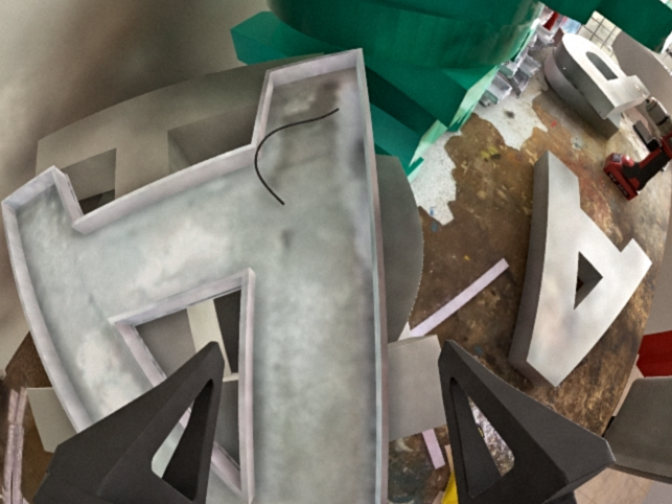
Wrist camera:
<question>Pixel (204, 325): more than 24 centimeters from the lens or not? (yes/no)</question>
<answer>no</answer>
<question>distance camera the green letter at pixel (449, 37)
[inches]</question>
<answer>7.5</answer>
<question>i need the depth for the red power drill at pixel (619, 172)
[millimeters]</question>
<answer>473</answer>
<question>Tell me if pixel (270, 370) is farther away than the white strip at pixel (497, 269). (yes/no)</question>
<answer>no</answer>
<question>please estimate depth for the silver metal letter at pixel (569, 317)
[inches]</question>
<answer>14.5</answer>
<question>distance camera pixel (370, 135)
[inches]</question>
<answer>6.7</answer>
